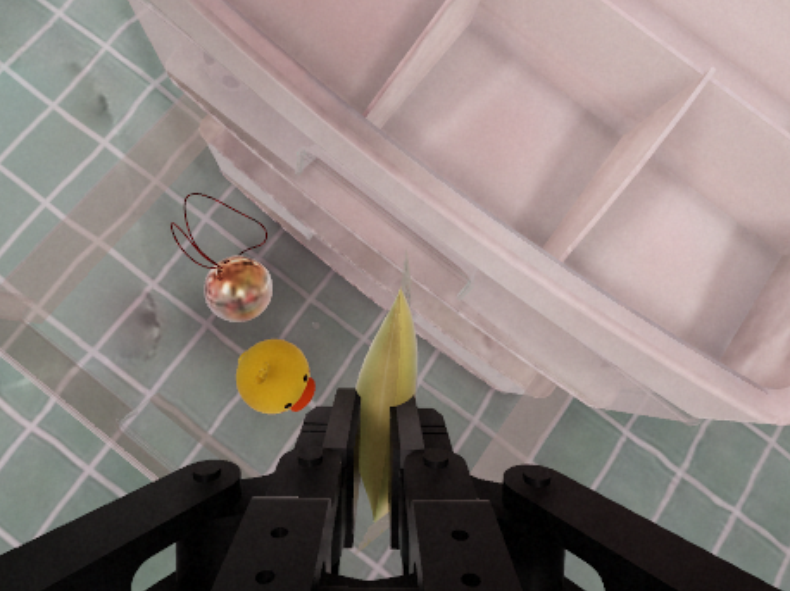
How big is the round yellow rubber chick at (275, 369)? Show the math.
True size: about 3.0 cm
Edges: (275, 339), (275, 413)
Size in the image = 413 - 339 = 74 px
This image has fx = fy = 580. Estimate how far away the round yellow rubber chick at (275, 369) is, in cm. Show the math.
Distance from the camera = focal length * true size / size in the image = 580 * 3.0 / 74 = 23.5 cm
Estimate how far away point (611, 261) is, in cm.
16.8
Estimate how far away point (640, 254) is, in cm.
16.9
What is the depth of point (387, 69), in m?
0.173
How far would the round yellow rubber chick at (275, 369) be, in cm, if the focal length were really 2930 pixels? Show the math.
Distance from the camera = focal length * true size / size in the image = 2930 * 3.0 / 74 = 118.8 cm
